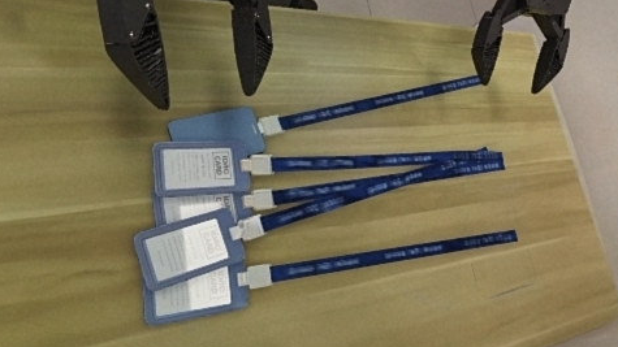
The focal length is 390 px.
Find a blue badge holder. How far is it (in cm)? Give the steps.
Location: (221, 156)
Endpoints: (200, 141), (201, 194)
Span in the image = sqrt((201 - 200)^2 + (194 - 141)^2) = 53 px
True span: about 6.8 cm
Distance = focal length * true span / span in the image = 390 * 6.8 / 53 = 50.0 cm
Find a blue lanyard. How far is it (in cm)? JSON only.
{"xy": [349, 185], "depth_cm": 55.6}
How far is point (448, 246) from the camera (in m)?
0.594
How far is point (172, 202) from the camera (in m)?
0.458
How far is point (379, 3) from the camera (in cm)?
169.4
